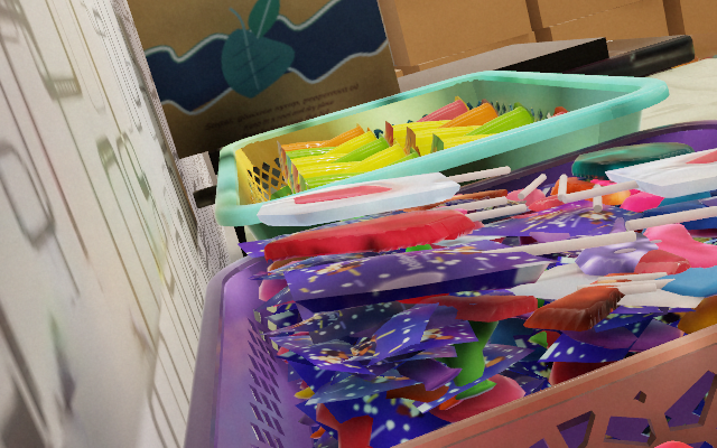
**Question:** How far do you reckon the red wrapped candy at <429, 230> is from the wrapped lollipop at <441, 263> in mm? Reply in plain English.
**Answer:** About 53 millimetres apart.

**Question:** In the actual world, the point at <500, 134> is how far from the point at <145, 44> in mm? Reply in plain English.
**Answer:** They're about 587 millimetres apart.

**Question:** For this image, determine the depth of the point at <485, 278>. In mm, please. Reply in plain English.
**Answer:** Around 199 millimetres.

